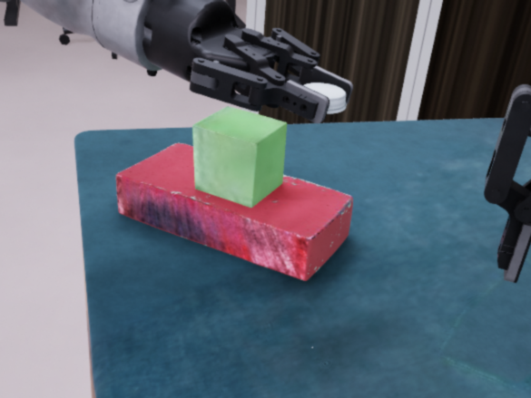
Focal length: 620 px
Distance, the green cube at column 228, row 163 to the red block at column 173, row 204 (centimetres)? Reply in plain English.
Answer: Measured point to point, the green cube at column 228, row 163 and the red block at column 173, row 204 are 7.6 cm apart.
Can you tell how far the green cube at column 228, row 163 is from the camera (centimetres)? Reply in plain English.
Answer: Relative to the camera, the green cube at column 228, row 163 sits at a depth of 60.3 cm.
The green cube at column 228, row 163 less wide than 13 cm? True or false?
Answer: true
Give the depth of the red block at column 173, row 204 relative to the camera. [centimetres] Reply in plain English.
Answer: The z-distance from the camera to the red block at column 173, row 204 is 63.3 cm.
